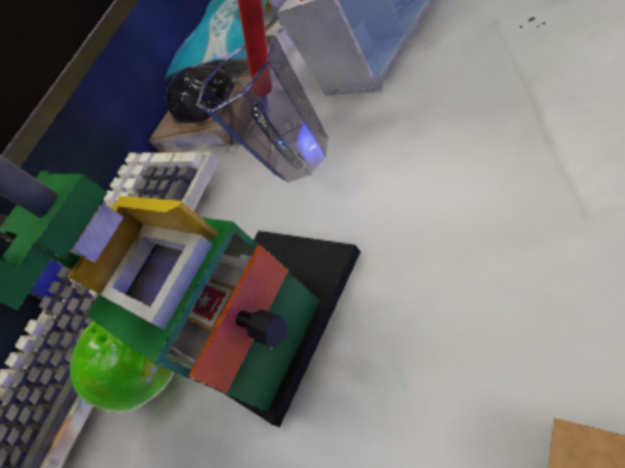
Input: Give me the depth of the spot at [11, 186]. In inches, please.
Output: The spot at [11, 186] sits about 5.7 inches away.
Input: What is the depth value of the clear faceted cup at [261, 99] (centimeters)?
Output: 30.3 centimeters.
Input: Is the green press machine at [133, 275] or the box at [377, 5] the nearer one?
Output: Looks like the green press machine.
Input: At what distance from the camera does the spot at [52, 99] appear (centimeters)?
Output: It's roughly 32.5 centimeters from the lens.
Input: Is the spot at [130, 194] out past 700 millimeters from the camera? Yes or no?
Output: No.
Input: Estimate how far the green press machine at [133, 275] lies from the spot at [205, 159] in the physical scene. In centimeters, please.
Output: Straight line: 22.1 centimeters.
